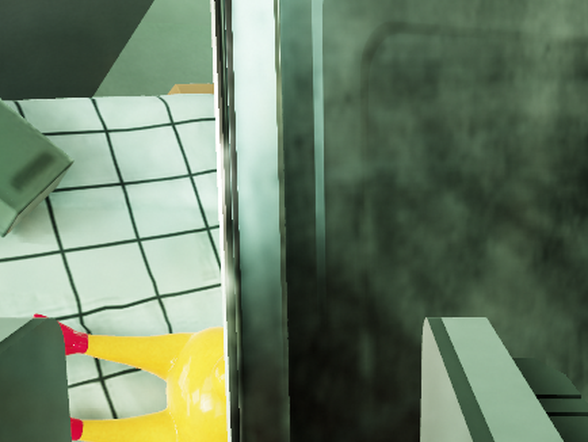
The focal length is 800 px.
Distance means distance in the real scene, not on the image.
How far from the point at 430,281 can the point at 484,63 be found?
1.80 inches

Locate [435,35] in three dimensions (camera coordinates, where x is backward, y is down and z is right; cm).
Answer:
(-15.0, -3.5, 2.7)

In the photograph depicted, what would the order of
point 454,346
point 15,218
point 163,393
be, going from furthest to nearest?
point 163,393
point 15,218
point 454,346

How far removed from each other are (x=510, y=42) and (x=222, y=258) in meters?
0.09

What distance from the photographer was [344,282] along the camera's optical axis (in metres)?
0.14

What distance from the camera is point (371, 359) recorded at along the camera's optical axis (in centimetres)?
14.8

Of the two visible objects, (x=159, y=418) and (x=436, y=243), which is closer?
(x=436, y=243)

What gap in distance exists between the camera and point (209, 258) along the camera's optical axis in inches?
20.21

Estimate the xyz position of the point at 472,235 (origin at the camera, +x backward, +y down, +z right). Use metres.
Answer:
(-0.165, 0.003, 0.037)

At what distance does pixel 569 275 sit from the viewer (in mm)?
194

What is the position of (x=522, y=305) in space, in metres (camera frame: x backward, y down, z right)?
(-0.181, 0.019, 0.052)

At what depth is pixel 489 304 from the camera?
0.563 feet

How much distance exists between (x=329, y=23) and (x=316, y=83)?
0.033 feet

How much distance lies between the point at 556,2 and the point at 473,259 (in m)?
0.06

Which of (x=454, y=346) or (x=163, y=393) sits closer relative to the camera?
(x=454, y=346)

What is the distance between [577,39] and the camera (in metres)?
0.18

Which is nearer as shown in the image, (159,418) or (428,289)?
(428,289)

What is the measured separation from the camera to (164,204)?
51.4 centimetres

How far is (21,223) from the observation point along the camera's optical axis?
0.46 meters

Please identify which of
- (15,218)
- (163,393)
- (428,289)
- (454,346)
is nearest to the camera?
(454,346)

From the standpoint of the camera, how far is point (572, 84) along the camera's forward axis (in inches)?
7.28

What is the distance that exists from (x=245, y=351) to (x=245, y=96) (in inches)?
1.28

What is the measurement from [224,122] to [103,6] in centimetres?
63.6
